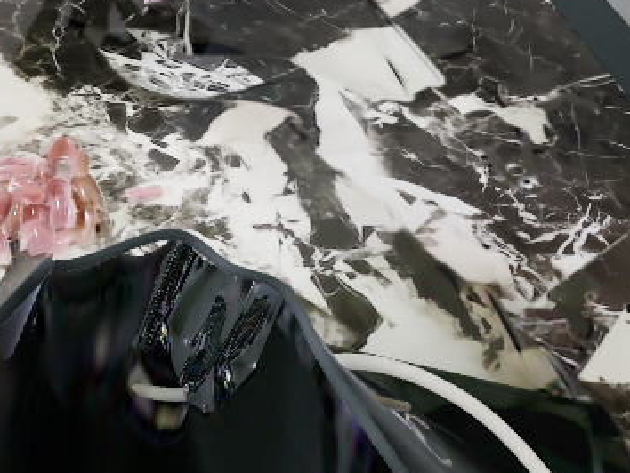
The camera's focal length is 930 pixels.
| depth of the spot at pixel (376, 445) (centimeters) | 25.5 |
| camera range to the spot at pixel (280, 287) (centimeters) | 28.5 |
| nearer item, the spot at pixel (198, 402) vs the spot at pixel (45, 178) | spot at pixel (198, 402) |
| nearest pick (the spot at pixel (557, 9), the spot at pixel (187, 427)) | spot at pixel (187, 427) |
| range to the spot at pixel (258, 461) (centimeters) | 27.3 |
